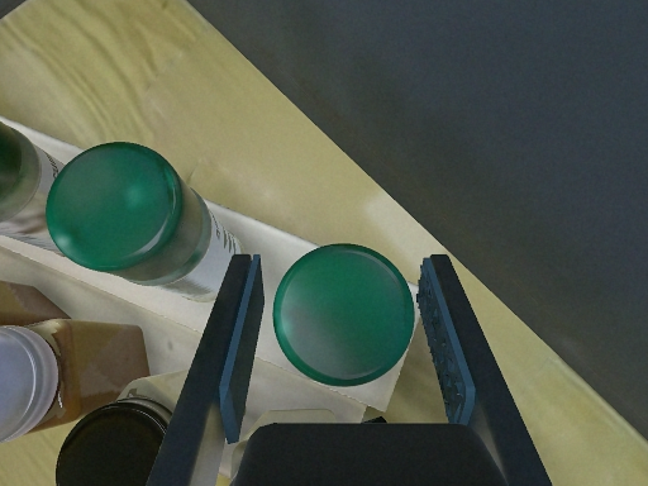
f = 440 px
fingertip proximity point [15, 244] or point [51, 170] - Point [51, 170]
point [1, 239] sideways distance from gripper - 16.1 cm left
